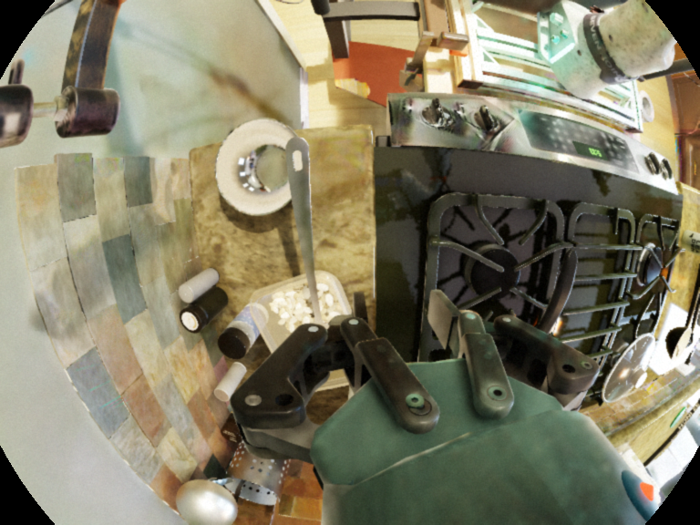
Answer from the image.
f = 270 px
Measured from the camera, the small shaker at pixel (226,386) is 0.403 m away.
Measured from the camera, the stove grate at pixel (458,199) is 0.325 m away.
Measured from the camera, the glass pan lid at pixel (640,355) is 0.324 m away.
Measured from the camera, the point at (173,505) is 0.223 m away.
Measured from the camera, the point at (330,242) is 0.389 m away.
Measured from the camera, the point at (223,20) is 0.378 m away.
